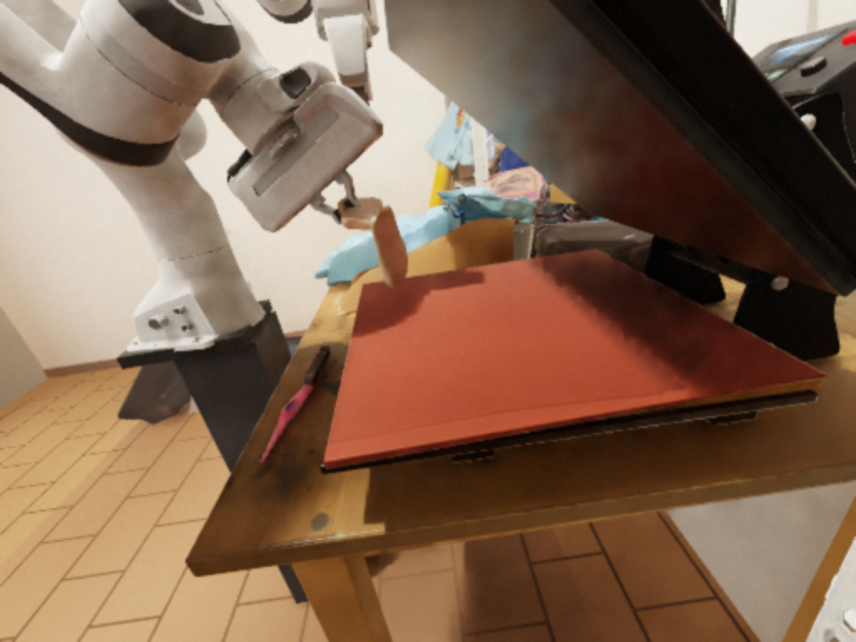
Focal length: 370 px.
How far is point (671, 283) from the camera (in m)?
0.51
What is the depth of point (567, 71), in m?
0.22
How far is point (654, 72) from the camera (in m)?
0.18
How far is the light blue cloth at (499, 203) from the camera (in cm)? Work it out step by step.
Real size ≈ 23.0 cm
Edge pixels: (438, 194), (539, 210)
Apparent size = √((539 − 438)² + (210 − 194)²) = 102 px
Depth = focal length × real size / apparent size = 370 × 23.0 / 102 = 83.4 cm
